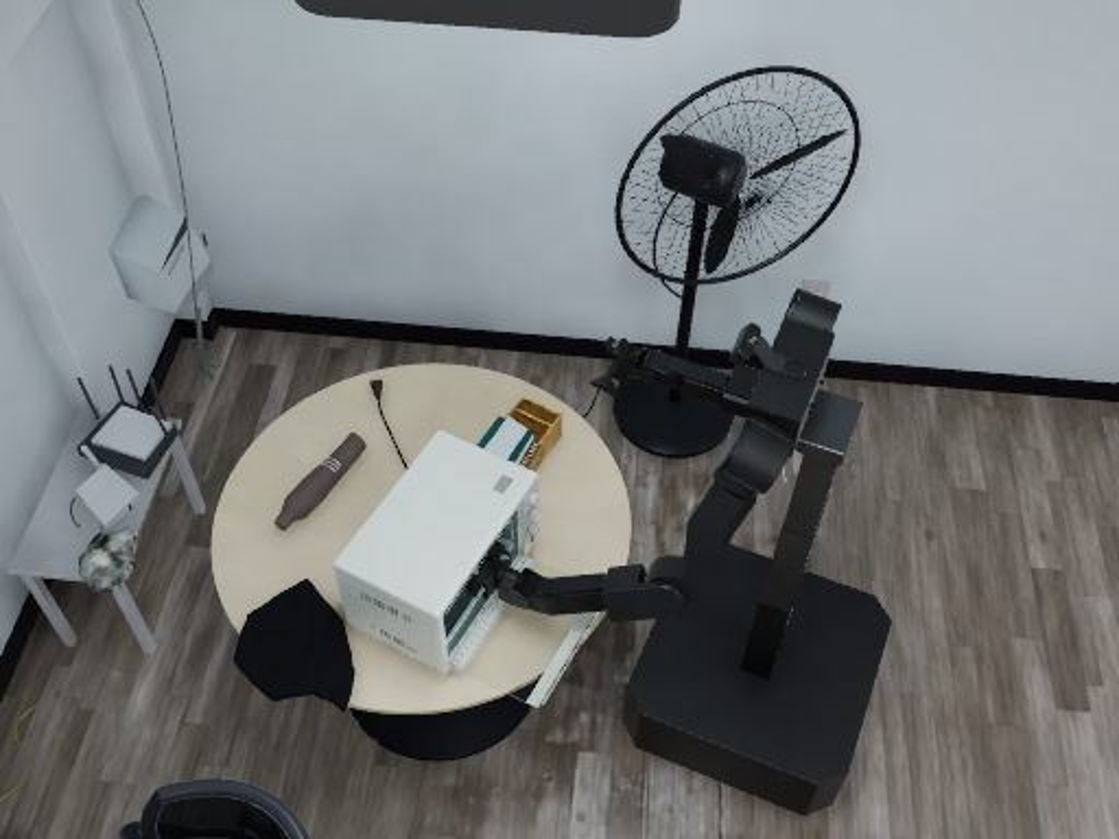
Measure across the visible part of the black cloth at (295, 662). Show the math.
Real size ≈ 23.2 cm
Opposite edges: (261, 692), (343, 622)
Size in pixels = √((343 - 261)² + (692 - 622)²) = 108 px
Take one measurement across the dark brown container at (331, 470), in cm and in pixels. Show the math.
Real size ≈ 30.7 cm
Opposite edges: (276, 526), (362, 440)
Size in pixels = √((362 - 276)² + (526 - 440)²) = 122 px
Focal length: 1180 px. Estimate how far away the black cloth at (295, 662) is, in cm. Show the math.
Distance = focal length × real size / size in pixels = 1180 × 23.2 / 108 = 253.5 cm
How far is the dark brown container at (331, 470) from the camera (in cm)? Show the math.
Distance = focal length × real size / size in pixels = 1180 × 30.7 / 122 = 296.9 cm
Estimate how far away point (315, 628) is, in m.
2.67
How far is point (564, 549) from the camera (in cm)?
284.1
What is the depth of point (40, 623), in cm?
352.9
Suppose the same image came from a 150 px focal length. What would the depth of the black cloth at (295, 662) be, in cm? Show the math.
Distance = focal length × real size / size in pixels = 150 × 23.2 / 108 = 32.2 cm
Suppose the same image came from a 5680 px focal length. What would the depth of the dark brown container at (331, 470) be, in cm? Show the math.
Distance = focal length × real size / size in pixels = 5680 × 30.7 / 122 = 1429.3 cm
